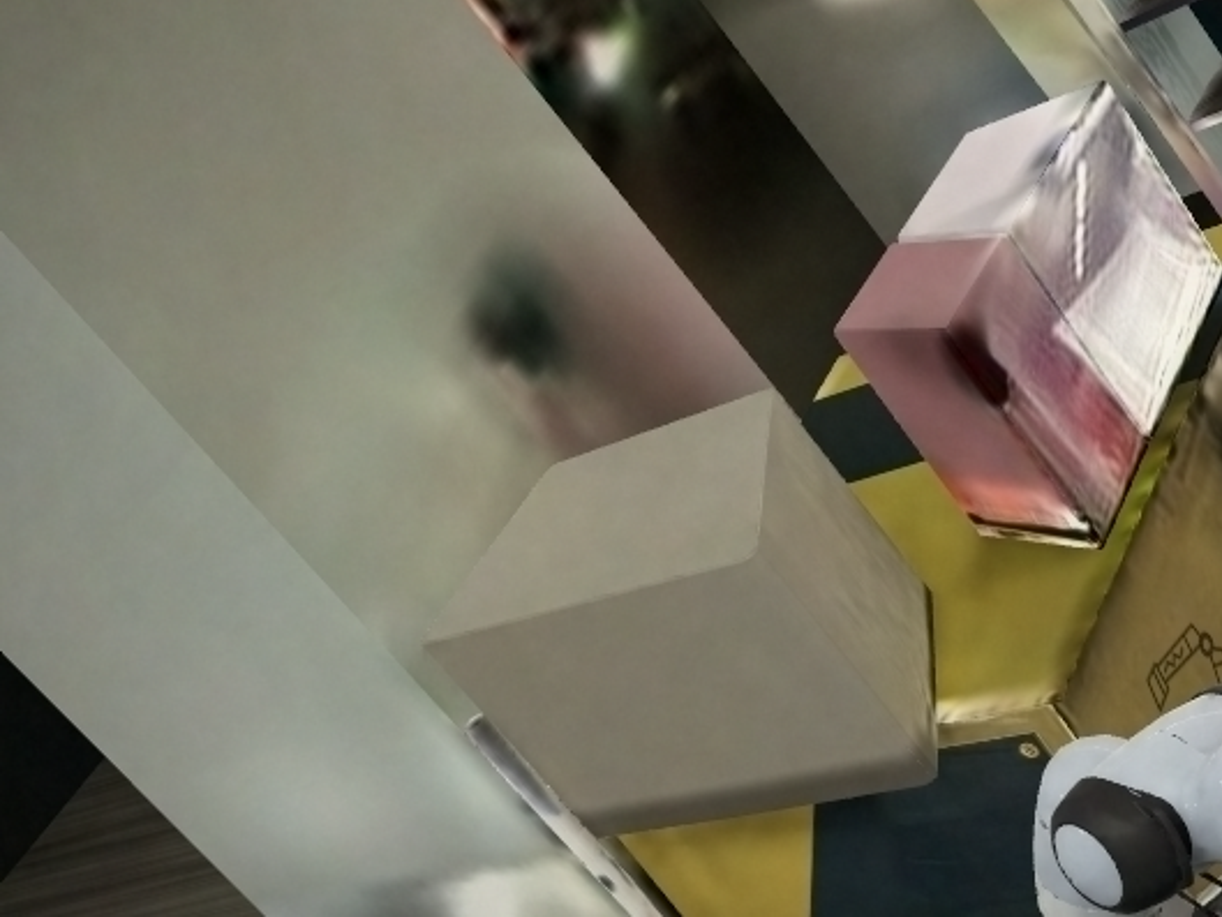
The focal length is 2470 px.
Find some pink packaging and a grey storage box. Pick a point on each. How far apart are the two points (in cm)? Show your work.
Pink packaging: pixel (992, 370), depth ≈ 237.2 cm
Grey storage box: pixel (689, 597), depth ≈ 226.8 cm
Difference across the image ≈ 35.0 cm
Depth difference = 237.2 - 226.8 = 10.4 cm
Straight-line distance = sqrt(difference across the image^2 + depth difference^2) = sqrt(35.0^2 + 10.4^2) = 36.5 cm
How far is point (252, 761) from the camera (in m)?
2.869
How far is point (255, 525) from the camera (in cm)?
255.9
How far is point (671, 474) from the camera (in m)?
2.466
